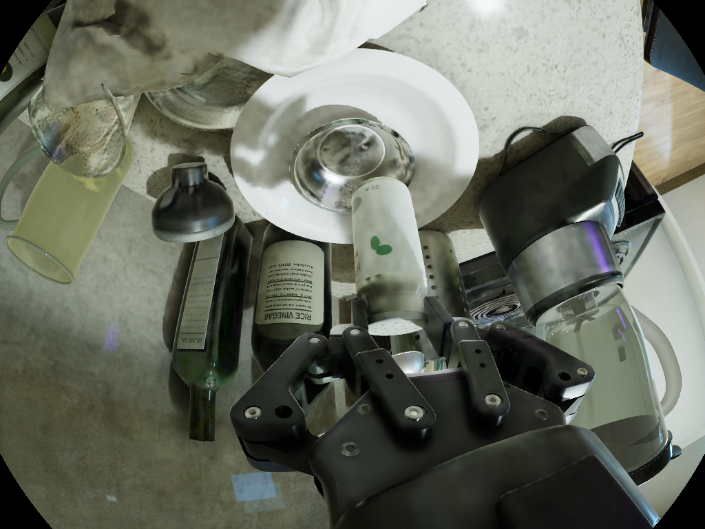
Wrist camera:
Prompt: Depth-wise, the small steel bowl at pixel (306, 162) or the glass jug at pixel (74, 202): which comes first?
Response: the glass jug

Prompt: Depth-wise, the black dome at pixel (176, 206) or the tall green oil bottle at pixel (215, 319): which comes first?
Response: the black dome

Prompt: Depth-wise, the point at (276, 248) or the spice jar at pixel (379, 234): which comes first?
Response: the spice jar at pixel (379, 234)

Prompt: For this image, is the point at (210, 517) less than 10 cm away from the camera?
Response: no

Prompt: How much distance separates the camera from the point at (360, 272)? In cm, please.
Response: about 16.7 cm

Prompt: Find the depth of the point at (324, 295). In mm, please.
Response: about 310 mm

